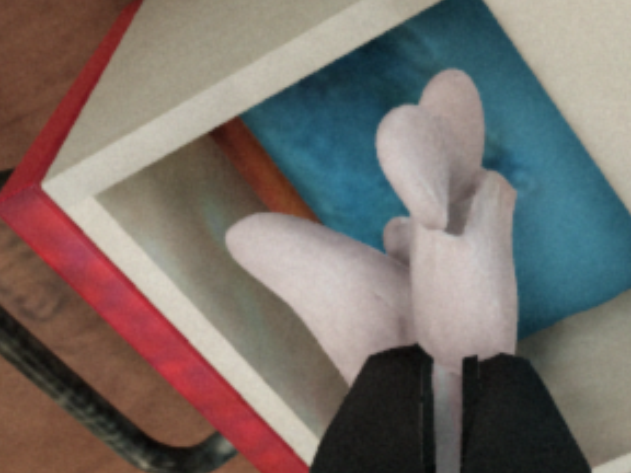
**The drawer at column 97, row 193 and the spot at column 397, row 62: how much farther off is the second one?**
3.1 centimeters

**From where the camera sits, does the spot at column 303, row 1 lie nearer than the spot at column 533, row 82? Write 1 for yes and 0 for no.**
1

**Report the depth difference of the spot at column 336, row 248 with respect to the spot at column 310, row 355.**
-4.0 centimeters

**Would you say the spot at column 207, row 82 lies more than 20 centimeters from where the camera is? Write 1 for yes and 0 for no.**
0

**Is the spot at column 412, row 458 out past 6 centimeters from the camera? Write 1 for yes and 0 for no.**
1

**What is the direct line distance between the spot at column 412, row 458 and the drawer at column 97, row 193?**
6.5 centimeters

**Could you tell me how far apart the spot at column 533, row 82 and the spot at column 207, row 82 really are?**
7.0 centimeters

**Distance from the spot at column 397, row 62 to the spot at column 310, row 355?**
6.2 centimeters

